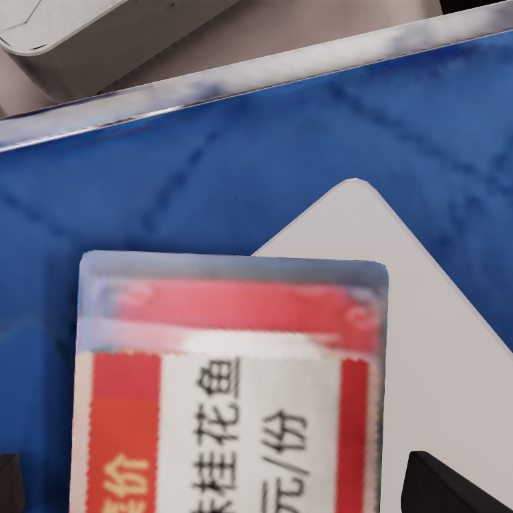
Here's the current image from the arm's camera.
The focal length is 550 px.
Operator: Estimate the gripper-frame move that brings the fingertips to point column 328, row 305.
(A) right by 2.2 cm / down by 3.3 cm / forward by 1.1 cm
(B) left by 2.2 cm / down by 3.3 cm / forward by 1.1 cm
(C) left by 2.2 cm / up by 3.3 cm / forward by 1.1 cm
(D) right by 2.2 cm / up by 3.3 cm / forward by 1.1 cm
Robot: D
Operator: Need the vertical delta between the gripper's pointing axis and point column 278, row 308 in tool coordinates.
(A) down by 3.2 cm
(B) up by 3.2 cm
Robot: B
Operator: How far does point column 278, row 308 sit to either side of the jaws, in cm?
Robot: right by 1.3 cm
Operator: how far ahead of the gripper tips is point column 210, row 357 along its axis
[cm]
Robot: 0.7 cm
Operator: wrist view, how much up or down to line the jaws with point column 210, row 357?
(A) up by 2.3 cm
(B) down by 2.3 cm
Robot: A
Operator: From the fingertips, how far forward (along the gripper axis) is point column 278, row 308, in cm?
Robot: 1.1 cm
